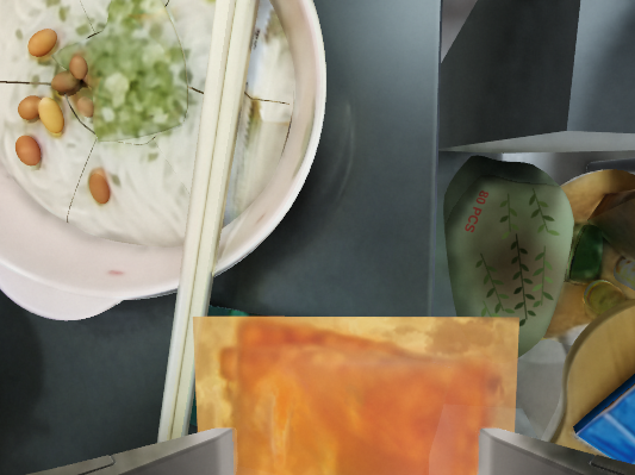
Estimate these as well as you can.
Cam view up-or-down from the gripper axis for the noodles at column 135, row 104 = up
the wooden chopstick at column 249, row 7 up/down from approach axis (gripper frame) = up 12 cm
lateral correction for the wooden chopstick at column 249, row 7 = left
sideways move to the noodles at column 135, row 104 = left 9 cm
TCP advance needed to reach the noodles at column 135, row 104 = 8 cm
